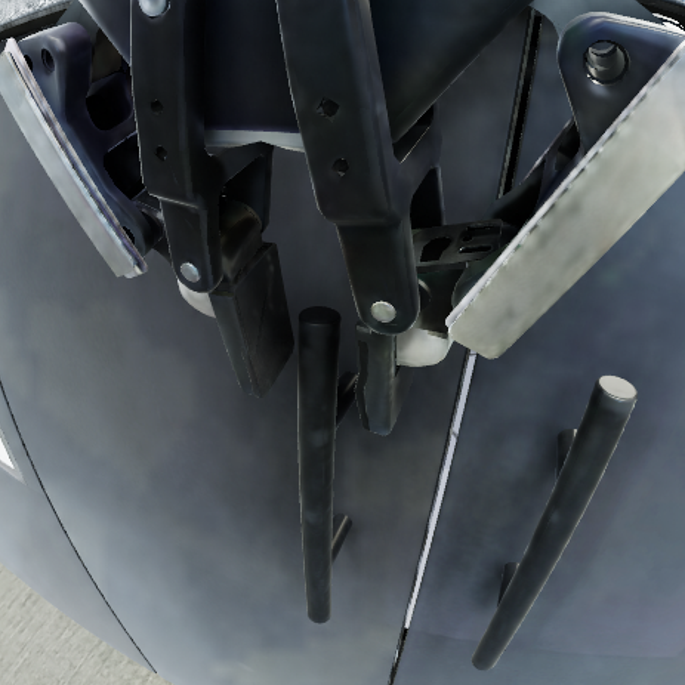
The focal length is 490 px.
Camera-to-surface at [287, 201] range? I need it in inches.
6

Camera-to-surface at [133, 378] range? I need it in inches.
9

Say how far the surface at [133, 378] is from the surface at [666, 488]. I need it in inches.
9

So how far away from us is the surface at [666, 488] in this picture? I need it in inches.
6

